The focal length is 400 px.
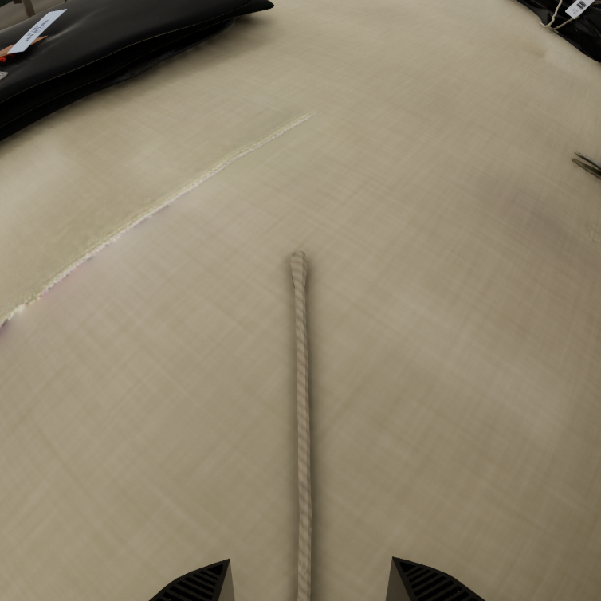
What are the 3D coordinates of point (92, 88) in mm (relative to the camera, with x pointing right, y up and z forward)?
(-211, 218, 335)

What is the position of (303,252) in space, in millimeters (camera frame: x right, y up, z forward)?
(2, 28, 230)

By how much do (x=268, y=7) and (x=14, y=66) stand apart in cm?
31.3

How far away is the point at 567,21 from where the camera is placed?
49.4cm

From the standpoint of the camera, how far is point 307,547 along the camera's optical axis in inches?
5.92

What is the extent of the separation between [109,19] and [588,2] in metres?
0.787

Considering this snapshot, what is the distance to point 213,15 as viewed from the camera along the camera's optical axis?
33.4cm

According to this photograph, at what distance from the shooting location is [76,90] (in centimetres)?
33.0

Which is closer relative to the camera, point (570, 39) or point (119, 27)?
point (119, 27)

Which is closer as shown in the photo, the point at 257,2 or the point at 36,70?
the point at 36,70

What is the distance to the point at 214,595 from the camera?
8.5 centimetres

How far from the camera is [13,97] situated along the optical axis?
0.309 metres

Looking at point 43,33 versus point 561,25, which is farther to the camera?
point 561,25

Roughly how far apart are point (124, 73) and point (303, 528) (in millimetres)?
423

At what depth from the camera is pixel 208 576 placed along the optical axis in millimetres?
93

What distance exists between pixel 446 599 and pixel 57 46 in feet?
1.679

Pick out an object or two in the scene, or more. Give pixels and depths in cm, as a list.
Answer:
- folded dark garment (152, 12): 34.8 cm

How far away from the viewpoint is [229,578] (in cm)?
9.8
